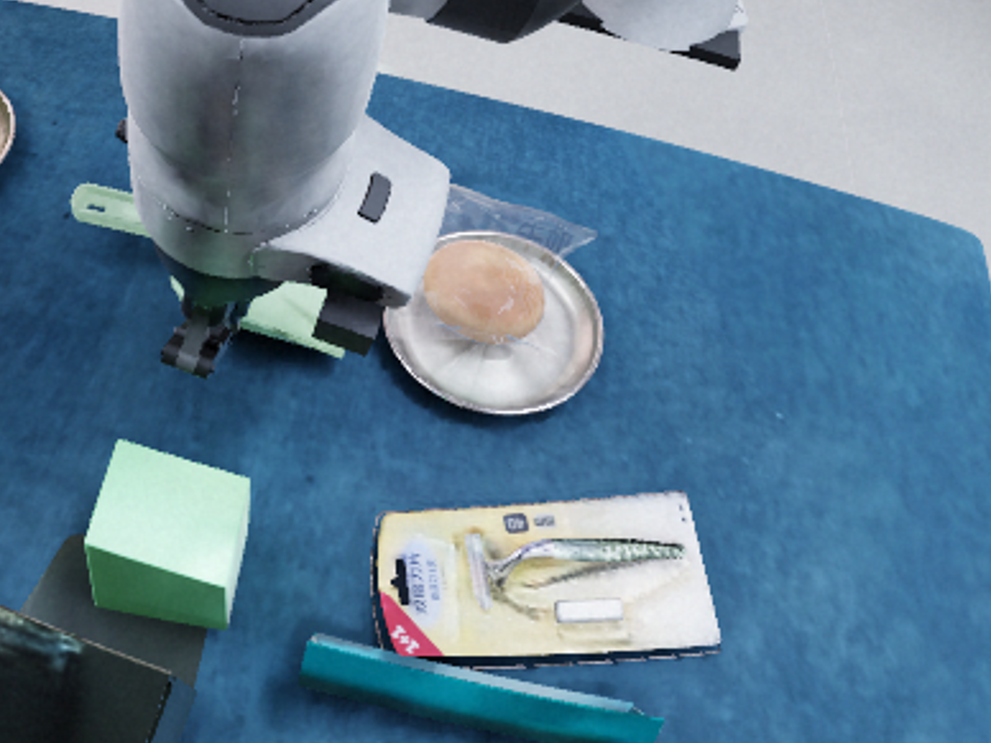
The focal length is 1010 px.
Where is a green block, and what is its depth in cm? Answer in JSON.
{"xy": [197, 532], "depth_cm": 44.9}
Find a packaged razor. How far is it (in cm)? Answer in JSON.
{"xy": [552, 562], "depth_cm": 52.3}
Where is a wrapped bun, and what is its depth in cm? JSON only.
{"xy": [489, 254], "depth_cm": 60.8}
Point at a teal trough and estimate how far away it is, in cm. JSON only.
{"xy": [637, 731], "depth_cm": 42.6}
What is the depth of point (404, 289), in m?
0.40
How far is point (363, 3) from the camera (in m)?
0.28
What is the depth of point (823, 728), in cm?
47.8
